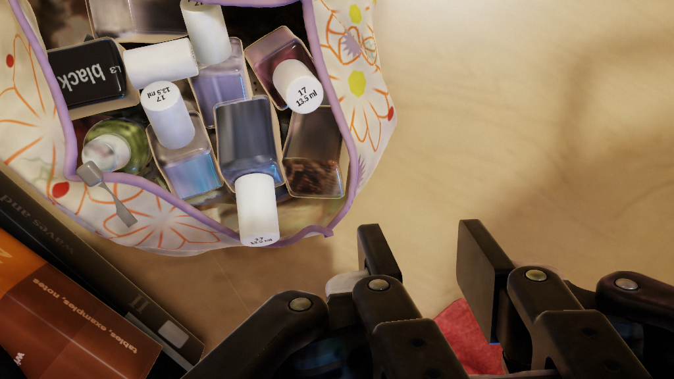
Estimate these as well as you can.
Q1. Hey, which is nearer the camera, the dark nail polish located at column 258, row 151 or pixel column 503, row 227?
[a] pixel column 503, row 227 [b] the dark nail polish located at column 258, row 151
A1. b

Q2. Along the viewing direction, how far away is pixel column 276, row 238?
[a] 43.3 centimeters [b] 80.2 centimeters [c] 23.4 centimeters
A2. c

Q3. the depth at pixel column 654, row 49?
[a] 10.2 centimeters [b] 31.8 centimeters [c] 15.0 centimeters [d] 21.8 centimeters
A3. b

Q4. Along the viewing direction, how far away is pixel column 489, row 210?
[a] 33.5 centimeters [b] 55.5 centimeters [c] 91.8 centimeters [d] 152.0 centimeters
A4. a

